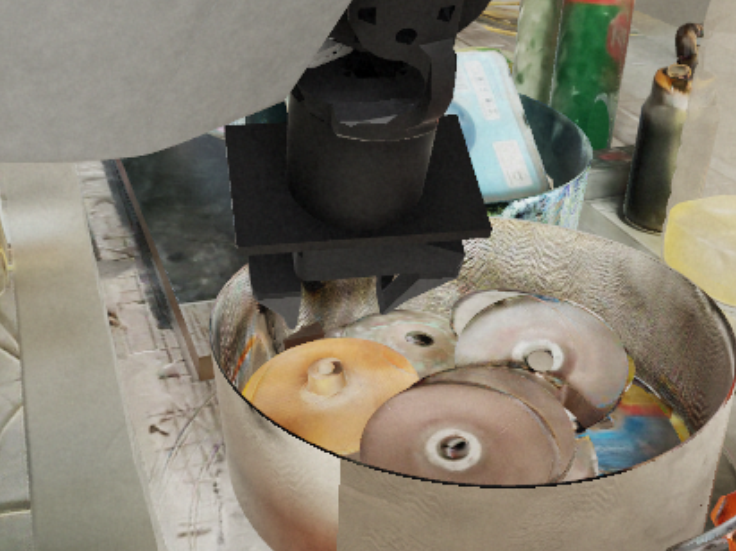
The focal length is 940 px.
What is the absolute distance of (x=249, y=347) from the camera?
22.96 inches

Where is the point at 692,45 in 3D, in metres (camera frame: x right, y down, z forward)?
(0.251, -0.178, 0.721)

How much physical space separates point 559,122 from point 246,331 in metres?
0.377

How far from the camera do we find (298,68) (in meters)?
0.261

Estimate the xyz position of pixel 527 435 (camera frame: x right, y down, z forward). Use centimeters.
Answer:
(8.7, 8.7, 51.1)

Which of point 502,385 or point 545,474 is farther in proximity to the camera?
point 502,385

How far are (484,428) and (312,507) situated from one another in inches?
4.92

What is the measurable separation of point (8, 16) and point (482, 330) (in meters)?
0.439

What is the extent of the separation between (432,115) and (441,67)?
0.019m

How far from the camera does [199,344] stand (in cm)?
60.9

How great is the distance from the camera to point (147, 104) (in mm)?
217

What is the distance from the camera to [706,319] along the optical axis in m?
0.544

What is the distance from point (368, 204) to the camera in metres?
0.358

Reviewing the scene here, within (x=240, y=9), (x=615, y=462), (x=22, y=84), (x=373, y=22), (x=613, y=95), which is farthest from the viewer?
(x=613, y=95)

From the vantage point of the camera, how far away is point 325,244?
1.204ft

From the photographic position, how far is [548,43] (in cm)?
92.0

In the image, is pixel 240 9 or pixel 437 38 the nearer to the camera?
pixel 240 9

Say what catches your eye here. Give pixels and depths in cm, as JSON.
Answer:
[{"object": "grey disc", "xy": [579, 346], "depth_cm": 56.9}]
